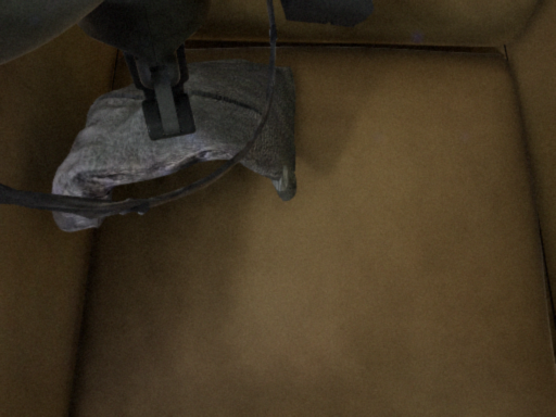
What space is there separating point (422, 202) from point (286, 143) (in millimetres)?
185

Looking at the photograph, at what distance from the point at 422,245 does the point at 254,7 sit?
1.174ft

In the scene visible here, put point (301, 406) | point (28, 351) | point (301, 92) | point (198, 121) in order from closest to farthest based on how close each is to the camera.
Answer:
point (198, 121)
point (28, 351)
point (301, 406)
point (301, 92)

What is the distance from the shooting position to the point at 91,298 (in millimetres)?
518

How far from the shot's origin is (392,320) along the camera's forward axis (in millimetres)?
496

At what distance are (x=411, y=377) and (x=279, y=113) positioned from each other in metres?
0.328

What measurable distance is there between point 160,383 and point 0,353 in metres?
0.178

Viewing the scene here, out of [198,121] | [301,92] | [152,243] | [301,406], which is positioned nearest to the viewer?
[198,121]

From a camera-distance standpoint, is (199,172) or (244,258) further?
(199,172)

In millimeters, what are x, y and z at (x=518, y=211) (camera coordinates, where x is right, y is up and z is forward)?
(301, -3, 558)

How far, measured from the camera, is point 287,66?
595 mm

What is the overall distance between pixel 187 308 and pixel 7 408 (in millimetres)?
185

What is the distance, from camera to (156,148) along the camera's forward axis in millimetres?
356

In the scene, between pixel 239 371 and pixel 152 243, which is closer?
pixel 239 371

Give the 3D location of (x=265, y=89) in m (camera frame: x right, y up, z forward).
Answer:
(-0.014, 0.134, 0.503)

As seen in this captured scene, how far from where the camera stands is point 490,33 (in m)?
0.610

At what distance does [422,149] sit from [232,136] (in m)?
0.283

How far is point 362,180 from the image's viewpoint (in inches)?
21.21

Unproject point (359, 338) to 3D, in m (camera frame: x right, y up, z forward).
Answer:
(0.090, -0.143, 0.491)

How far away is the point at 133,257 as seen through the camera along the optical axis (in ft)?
1.703

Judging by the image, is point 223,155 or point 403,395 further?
point 403,395

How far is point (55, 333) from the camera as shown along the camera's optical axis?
1.482ft

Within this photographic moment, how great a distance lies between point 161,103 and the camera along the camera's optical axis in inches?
9.95
